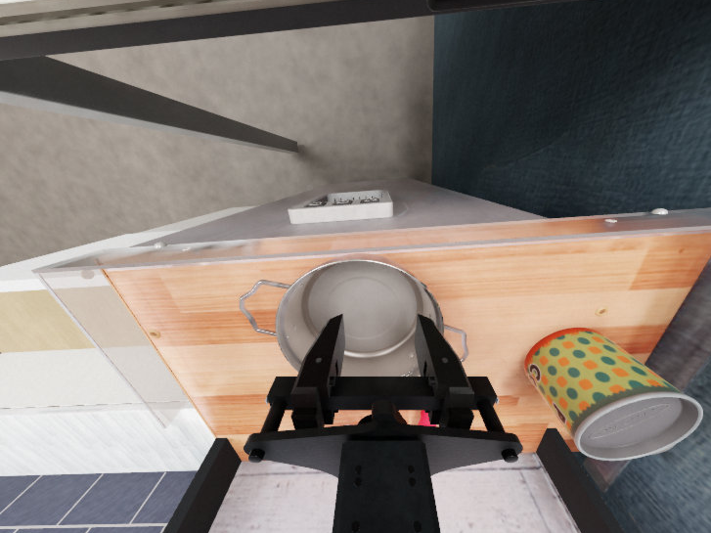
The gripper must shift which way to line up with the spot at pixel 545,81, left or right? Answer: Should be right.
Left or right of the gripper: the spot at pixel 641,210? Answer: From what I can see, right.
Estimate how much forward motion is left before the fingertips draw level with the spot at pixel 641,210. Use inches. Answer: 3.3 in more.
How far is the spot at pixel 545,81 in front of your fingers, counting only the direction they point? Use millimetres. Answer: 258 mm forward.
